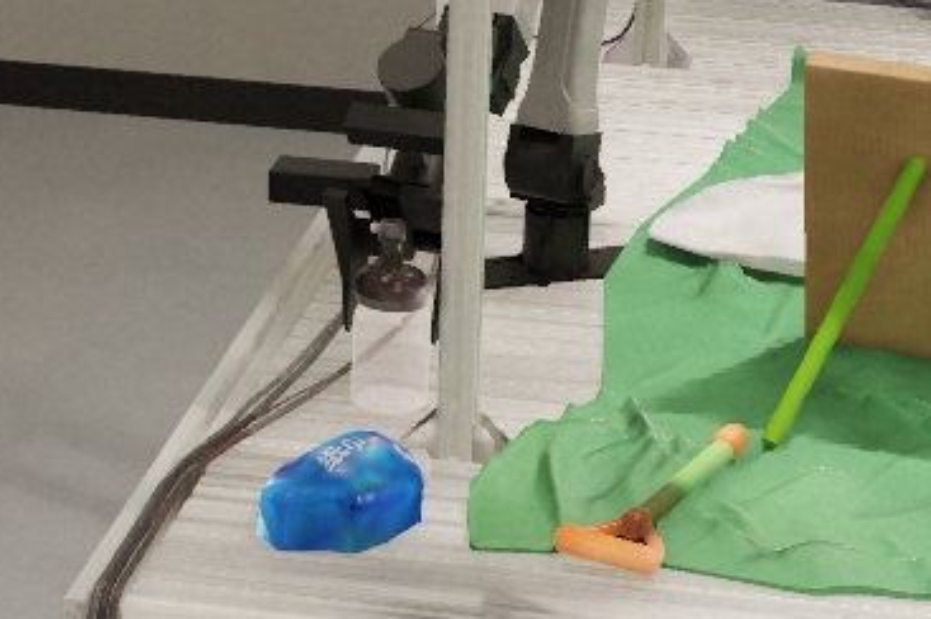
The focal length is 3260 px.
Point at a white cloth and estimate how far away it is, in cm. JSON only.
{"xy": [759, 229], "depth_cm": 308.1}
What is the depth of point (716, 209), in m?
3.135
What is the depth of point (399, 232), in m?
2.691
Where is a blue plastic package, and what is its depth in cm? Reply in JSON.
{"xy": [376, 483], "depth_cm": 252.2}
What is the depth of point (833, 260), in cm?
281.1
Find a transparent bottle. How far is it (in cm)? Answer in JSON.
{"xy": [381, 376], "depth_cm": 272.9}
